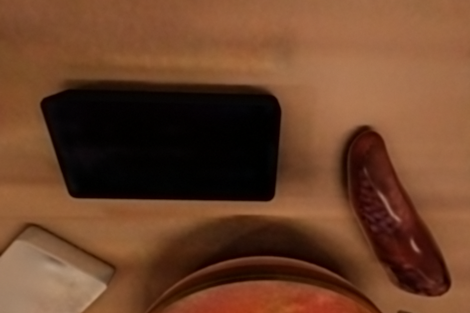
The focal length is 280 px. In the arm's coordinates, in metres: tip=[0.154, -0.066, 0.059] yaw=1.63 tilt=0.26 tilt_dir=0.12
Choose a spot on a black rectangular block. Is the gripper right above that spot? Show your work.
Black rectangular block: pixel (185, 135)
Going straight down, the gripper lands at: (246, 212)
Offset right in the picture ≈ -0.033 m
Offset up in the picture ≈ 0.073 m
Picture right, in the arm's axes = (cos(yaw), sin(yaw)) = (cos(1.63), sin(1.63)) = (-0.059, 0.998)
Picture up, in the arm's axes = (-sin(yaw), cos(yaw)) = (-0.998, -0.059)
Move = offset right × picture right + offset up × picture up = -0.033 × (-0.059, 0.998) + 0.073 × (-0.998, -0.059) = (-0.071, -0.037) m
Target = tip + move = (0.154, -0.066) + (-0.071, -0.037) = (0.083, -0.103) m
Length of the move = √((-0.071)² + (-0.037)²) = 0.080 m
Lined up (within 0.02 m)? 0.080 ≥ 0.02, so no
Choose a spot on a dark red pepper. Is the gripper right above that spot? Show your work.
Dark red pepper: pixel (372, 171)
Going straight down, the gripper lands at: (246, 212)
Offset right in the picture ≈ 0.079 m
Offset up in the picture ≈ 0.047 m
Picture right, in the arm's axes = (cos(yaw), sin(yaw)) = (cos(1.63), sin(1.63)) = (-0.059, 0.998)
Picture up, in the arm's axes = (-sin(yaw), cos(yaw)) = (-0.998, -0.059)
Move = offset right × picture right + offset up × picture up = 0.079 × (-0.059, 0.998) + 0.047 × (-0.998, -0.059) = (-0.052, 0.076) m
Target = tip + move = (0.154, -0.066) + (-0.052, 0.076) = (0.102, 0.010) m
Length of the move = √((-0.052)² + 0.076²) = 0.092 m
Lined up (within 0.02 m)? 0.092 ≥ 0.02, so no
